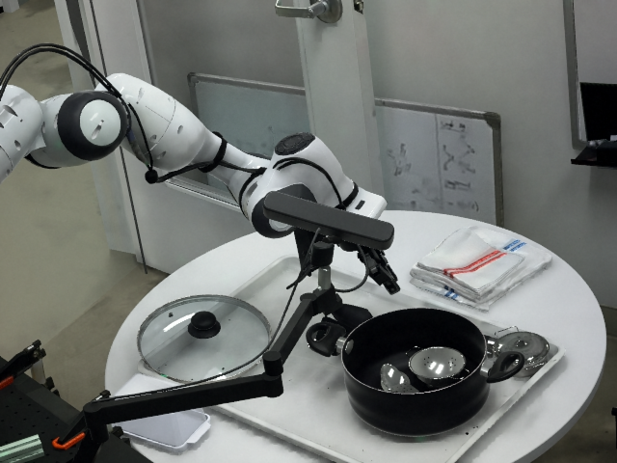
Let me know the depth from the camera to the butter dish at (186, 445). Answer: Approximately 2.63 metres.
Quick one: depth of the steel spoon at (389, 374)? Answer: Approximately 2.70 metres.
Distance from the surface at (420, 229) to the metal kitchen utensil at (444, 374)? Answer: Approximately 0.50 metres.
